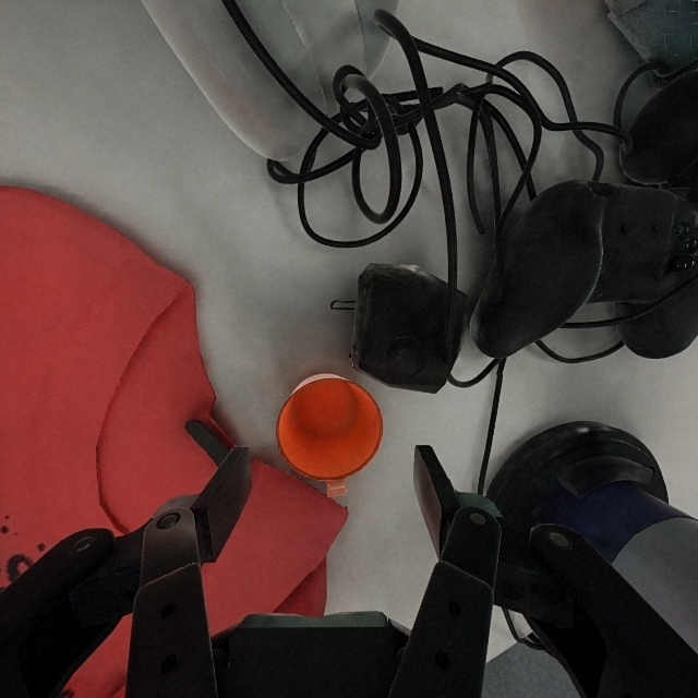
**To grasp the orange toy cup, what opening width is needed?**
The estimated width of the orange toy cup is 6.2 centimeters.

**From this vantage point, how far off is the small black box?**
The small black box sits 14.2 centimeters from the camera.

